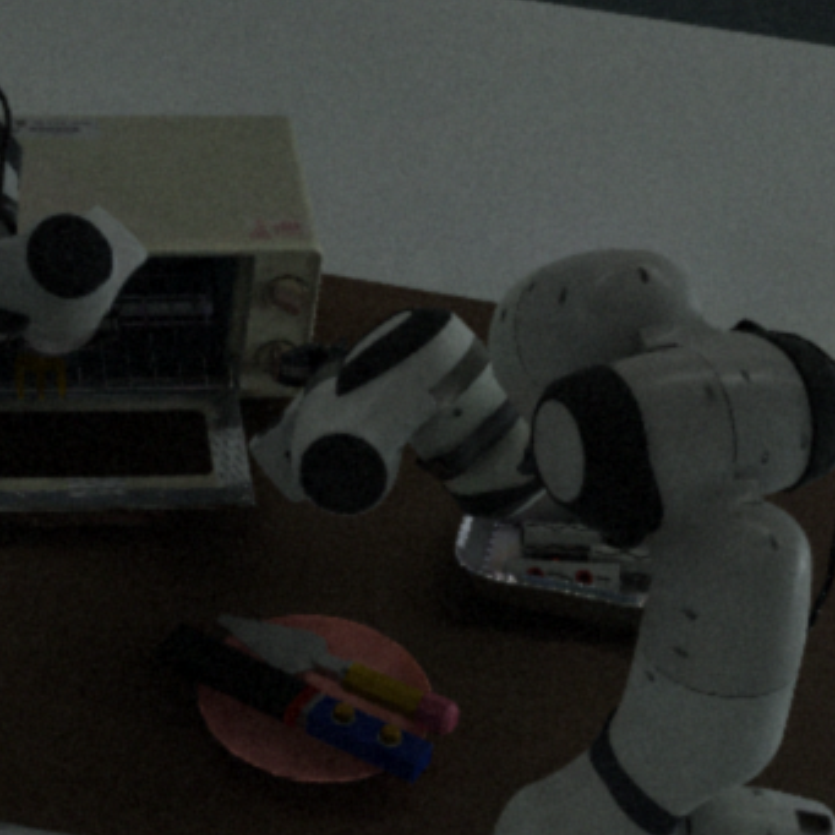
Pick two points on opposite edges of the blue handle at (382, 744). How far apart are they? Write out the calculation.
Real span ≈ 10.6 cm
Edge pixels: (311, 712), (428, 766)
Apparent span = sqrt((428 - 311)^2 + (766 - 712)^2) = 129 px
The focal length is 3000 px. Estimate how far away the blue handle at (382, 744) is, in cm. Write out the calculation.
Distance from the camera = focal length * real span / apparent span = 3000 * 10.6 / 129 = 246.5 cm
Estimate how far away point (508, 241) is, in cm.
306.7
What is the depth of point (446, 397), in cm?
232.0
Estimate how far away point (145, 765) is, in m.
2.468
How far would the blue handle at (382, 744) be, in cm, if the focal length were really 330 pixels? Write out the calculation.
Distance from the camera = focal length * real span / apparent span = 330 * 10.6 / 129 = 27.1 cm
